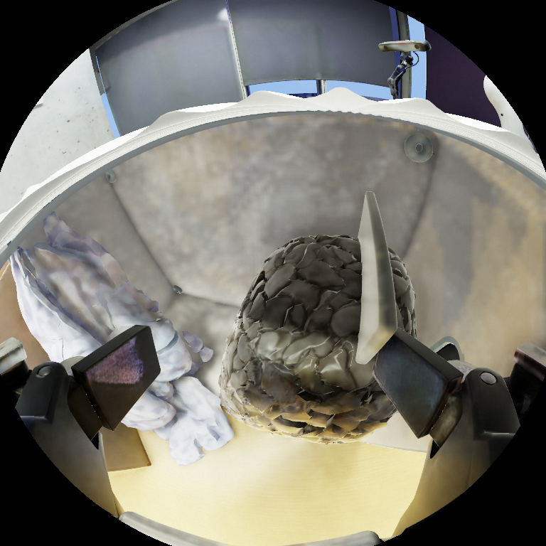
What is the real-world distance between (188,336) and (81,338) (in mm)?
137

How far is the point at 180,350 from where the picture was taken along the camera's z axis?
19.3 cm

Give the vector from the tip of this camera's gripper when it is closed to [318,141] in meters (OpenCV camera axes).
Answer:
(0.034, -0.115, 0.031)

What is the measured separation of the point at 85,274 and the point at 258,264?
0.18 meters

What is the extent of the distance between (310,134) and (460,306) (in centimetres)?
13.7

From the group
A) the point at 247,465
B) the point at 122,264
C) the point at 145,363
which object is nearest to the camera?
the point at 145,363

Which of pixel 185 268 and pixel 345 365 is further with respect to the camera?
pixel 185 268

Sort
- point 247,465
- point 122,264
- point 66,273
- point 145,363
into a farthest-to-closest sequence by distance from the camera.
point 122,264
point 247,465
point 66,273
point 145,363

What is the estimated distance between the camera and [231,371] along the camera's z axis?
10.1 cm

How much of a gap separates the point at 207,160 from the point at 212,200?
38 mm

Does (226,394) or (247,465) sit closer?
(226,394)

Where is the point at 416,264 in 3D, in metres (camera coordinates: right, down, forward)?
(0.115, -0.007, 0.132)

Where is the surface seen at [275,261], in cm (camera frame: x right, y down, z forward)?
(0.2, -0.7, 12.5)

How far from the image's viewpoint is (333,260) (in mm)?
107

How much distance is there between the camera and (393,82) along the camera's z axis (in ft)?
1.04

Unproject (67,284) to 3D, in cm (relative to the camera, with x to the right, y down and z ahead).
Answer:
(-19.4, 1.0, 11.8)

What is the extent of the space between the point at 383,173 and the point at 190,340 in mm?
272

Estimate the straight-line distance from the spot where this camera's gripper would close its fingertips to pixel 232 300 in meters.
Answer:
0.24

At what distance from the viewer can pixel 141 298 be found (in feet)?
0.65

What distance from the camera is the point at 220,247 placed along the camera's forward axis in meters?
0.21

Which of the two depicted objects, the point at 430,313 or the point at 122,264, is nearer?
the point at 430,313

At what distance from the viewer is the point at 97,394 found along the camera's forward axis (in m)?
0.03

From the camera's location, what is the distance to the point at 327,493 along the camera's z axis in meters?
0.13

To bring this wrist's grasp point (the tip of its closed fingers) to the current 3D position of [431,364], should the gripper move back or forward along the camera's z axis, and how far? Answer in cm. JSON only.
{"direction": "back", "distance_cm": 4.3}

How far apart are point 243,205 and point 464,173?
16.3cm

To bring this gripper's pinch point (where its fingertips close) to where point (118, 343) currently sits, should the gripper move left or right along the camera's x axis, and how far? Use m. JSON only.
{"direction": "left", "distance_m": 0.045}

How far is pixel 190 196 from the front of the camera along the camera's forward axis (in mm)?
172
